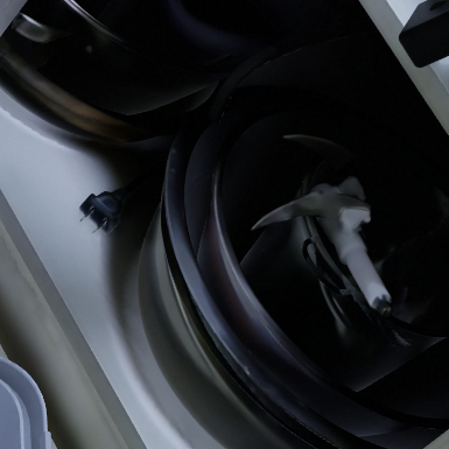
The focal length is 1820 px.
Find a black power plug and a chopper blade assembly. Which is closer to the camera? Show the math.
Black power plug: pixel (96, 211), depth ≈ 134.9 cm
Chopper blade assembly: pixel (341, 224), depth ≈ 122.5 cm
Compare the depths: 122.5 < 134.9
Closer: chopper blade assembly
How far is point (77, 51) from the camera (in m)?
1.34
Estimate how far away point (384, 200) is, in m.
1.34
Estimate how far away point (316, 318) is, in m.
1.24
